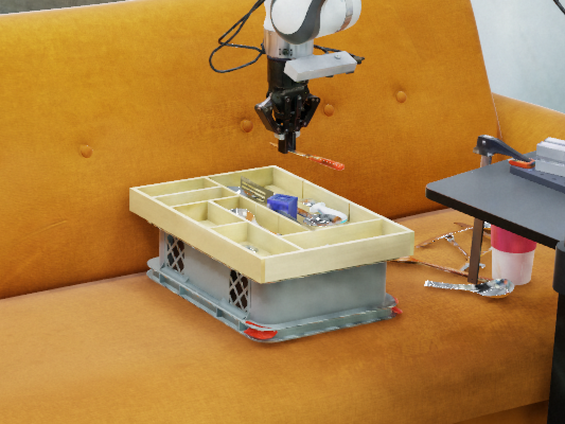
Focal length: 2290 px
> the depth at the red handled utensil at (313, 158)? [m]
4.03 m.
> What's the distance to the brown wooden spoon at (406, 259) from the camera position? [m]
4.13 m.
> At what distance from the camera does the silver serving spoon at (501, 292) appear? [m]
3.99 m.
> How far does the camera sit from the wooden cutlery tray at (217, 282)? [m]
3.86 m.
